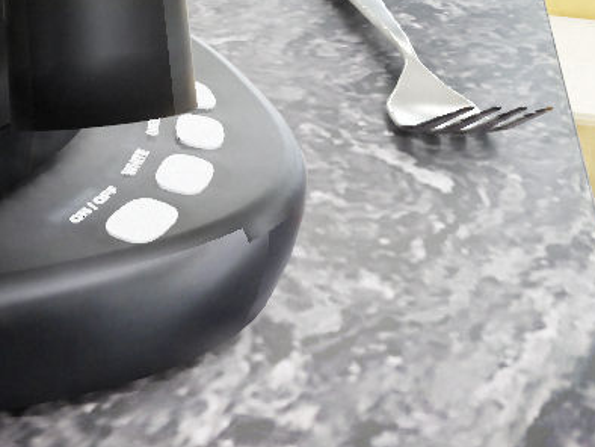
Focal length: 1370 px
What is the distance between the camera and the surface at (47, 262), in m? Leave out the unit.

0.227

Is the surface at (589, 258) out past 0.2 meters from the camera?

Yes.

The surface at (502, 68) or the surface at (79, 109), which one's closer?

surface at (79, 109)

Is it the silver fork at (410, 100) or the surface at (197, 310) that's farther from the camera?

silver fork at (410, 100)

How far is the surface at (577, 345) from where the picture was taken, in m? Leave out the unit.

0.277

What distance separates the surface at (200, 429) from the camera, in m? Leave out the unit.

0.240

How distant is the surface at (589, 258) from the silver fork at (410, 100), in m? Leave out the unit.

0.085

